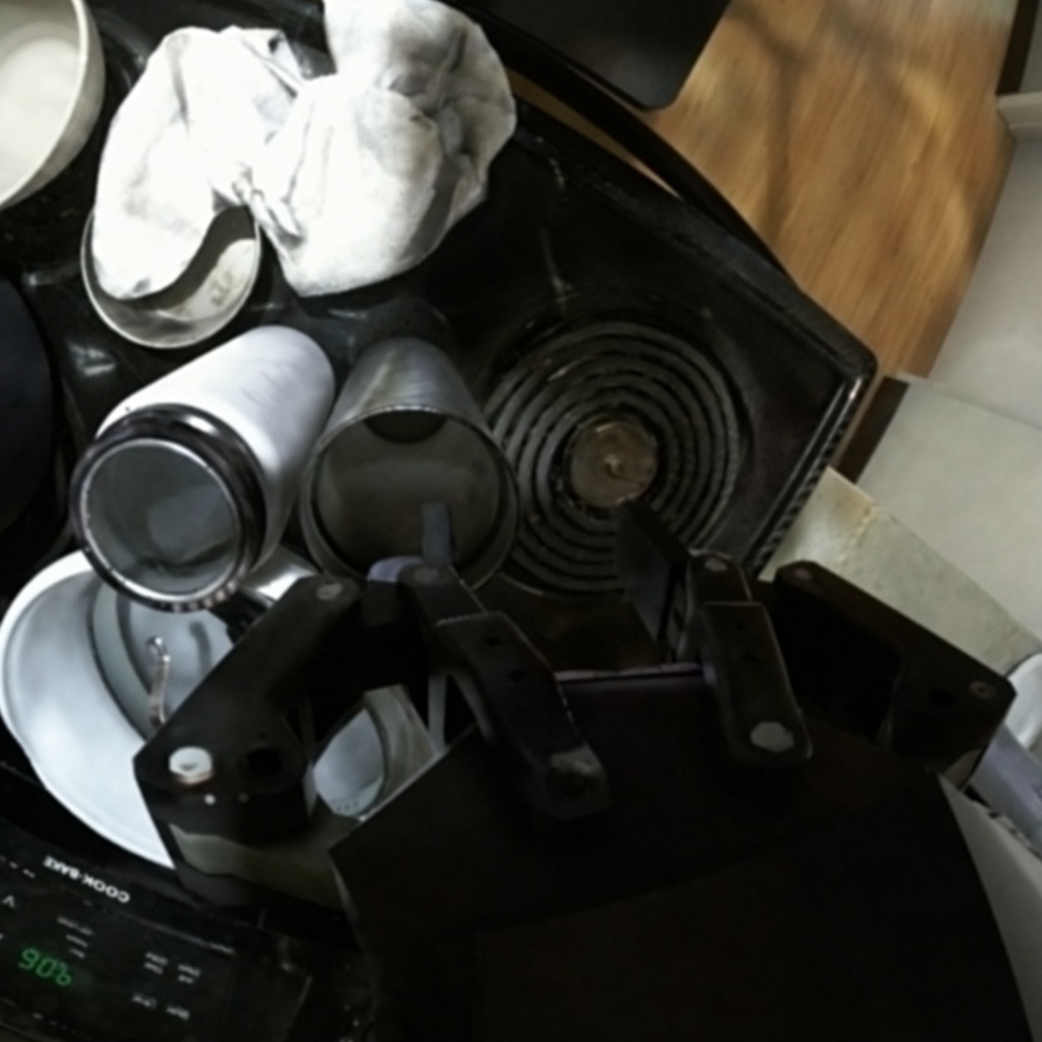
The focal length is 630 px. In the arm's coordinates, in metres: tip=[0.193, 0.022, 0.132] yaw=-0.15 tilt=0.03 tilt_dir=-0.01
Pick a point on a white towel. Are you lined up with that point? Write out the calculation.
White towel: pixel (251, 136)
Where the gripper would land: (498, 459)
Error right in the picture ≈ -0.115 m
Error up in the picture ≈ 0.139 m
Picture right, in the arm's axes = (cos(yaw), sin(yaw)) = (cos(-0.15), sin(-0.15)) = (0.989, -0.149)
Picture up, in the arm's axes = (-sin(yaw), cos(yaw)) = (0.149, 0.989)
Move = error right × picture right + error up × picture up = -0.115 × (0.989, -0.149) + 0.139 × (0.149, 0.989) = (-0.093, 0.155) m
New position = tip + move = (0.193, 0.022) + (-0.093, 0.155) = (0.100, 0.177) m
Length of the move = √((-0.093)² + 0.155²) = 0.181 m
Lined up (within 0.02 m)? 0.181 ≥ 0.02, so no
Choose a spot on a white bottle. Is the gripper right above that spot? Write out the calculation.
White bottle: pixel (171, 471)
Where the gripper would land: (498, 459)
Error right in the picture ≈ -0.142 m
Error up in the picture ≈ -0.022 m
Picture right, in the arm's axes = (cos(yaw), sin(yaw)) = (cos(-0.15), sin(-0.15)) = (0.989, -0.149)
Picture up, in the arm's axes = (-sin(yaw), cos(yaw)) = (0.149, 0.989)
Move = error right × picture right + error up × picture up = -0.142 × (0.989, -0.149) + (-0.022) × (0.149, 0.989) = (-0.144, -0.001) m
New position = tip + move = (0.193, 0.022) + (-0.144, -0.001) = (0.049, 0.021) m
Length of the move = √((-0.144)² + (-0.001)²) = 0.144 m
Lined up (within 0.02 m)? 0.144 ≥ 0.02, so no
